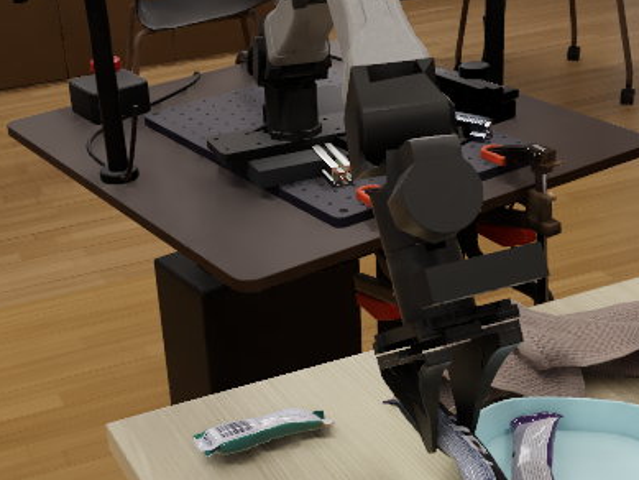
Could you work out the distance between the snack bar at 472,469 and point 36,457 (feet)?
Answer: about 5.3 feet
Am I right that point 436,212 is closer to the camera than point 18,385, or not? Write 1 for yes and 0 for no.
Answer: 1
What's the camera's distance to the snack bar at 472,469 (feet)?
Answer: about 2.9 feet
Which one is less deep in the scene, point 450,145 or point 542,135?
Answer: point 450,145
